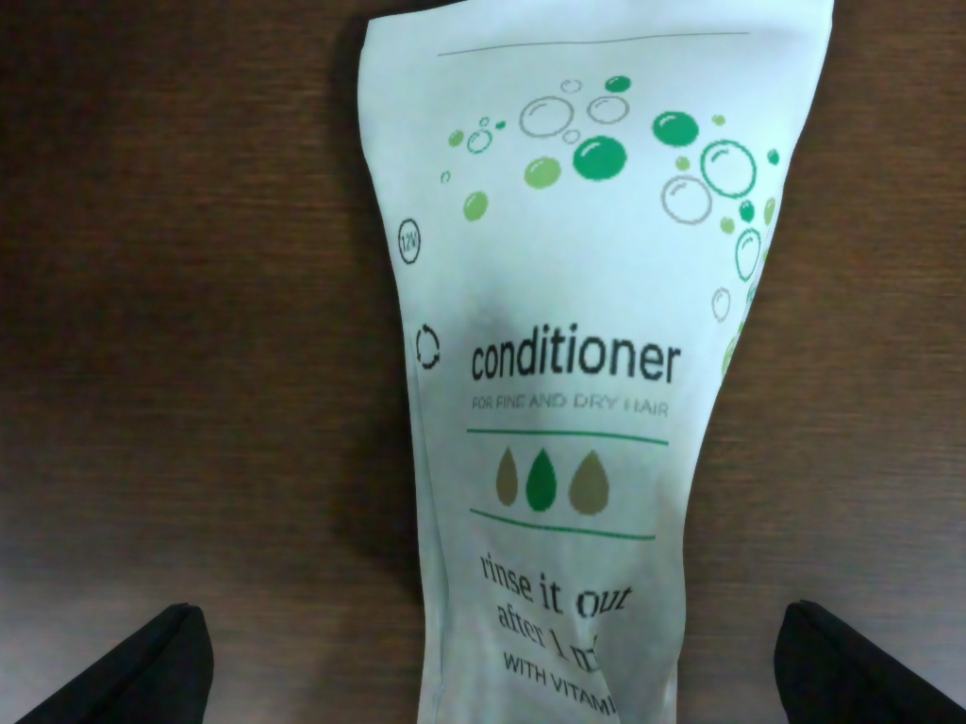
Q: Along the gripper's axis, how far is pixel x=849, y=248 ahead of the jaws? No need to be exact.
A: 5 cm more.
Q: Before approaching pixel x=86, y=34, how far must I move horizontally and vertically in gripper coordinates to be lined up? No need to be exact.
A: It's 8 cm left and 8 cm up.
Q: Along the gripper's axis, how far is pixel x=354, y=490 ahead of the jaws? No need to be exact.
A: 3 cm more.
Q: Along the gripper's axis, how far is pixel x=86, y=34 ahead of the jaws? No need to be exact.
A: 7 cm more.
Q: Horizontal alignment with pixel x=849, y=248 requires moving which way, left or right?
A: Right!
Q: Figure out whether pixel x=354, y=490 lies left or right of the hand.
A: Left.
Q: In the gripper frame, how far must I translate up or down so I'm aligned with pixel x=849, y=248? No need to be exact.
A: 5 cm up in the wrist view.
